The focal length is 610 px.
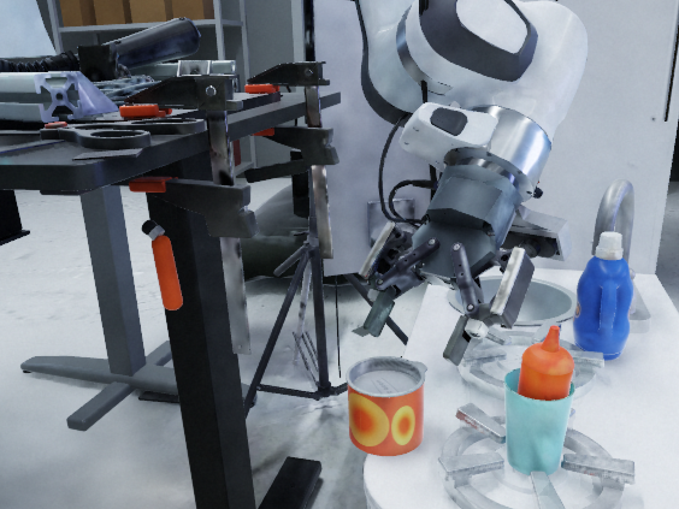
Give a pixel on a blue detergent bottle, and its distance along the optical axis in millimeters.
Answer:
(596,333), 619 millimeters

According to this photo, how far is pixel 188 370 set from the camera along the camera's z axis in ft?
2.363

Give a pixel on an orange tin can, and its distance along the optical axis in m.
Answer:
[378,432], 0.488 m

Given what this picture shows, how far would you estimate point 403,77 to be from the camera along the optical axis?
0.583m

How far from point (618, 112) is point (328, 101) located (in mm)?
380

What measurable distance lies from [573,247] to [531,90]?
392mm

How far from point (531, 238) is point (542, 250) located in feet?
0.051

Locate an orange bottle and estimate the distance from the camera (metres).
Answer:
(559, 385), 0.421 metres

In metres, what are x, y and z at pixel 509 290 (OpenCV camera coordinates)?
(0.133, 0.028, 0.483)

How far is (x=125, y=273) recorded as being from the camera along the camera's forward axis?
139.6 cm

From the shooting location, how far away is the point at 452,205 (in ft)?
1.722

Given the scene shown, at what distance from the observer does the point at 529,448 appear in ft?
1.442

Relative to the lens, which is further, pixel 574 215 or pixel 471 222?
pixel 574 215

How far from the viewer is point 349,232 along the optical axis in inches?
44.08

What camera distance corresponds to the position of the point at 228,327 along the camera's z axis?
758 mm

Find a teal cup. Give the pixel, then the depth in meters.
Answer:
(548, 430), 0.430 meters

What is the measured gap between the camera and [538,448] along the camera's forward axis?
1.433 ft

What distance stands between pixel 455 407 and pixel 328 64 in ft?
2.154

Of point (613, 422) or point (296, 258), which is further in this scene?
point (296, 258)

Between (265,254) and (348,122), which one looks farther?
(265,254)

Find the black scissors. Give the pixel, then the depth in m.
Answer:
(108,135), 0.458 m

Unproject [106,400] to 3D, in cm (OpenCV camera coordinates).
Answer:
(-53.1, 33.2, 138.0)
